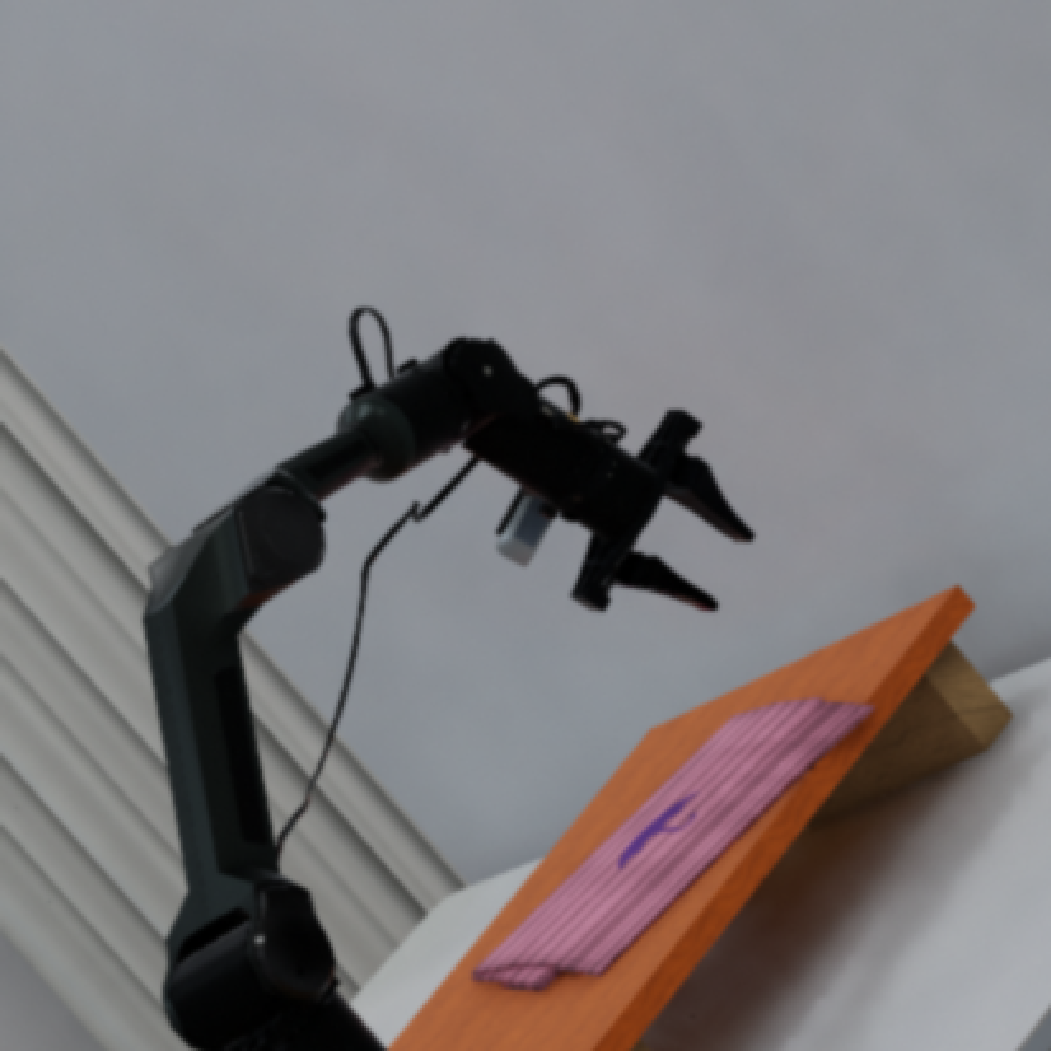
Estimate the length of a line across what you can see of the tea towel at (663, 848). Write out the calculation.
Real span ≈ 28.8 cm
Edge pixels: (520, 989), (818, 697)
Span in pixels = √((818 − 520)² + (989 − 697)²) = 417 px
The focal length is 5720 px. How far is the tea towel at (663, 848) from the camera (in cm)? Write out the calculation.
Depth = focal length × real span / span in pixels = 5720 × 28.8 / 417 = 395.1 cm
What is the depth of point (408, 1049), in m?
3.94
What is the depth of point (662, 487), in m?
3.77
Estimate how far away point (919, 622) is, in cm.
394.6
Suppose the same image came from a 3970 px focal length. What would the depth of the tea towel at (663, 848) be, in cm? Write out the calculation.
Depth = focal length × real span / span in pixels = 3970 × 28.8 / 417 = 274.2 cm
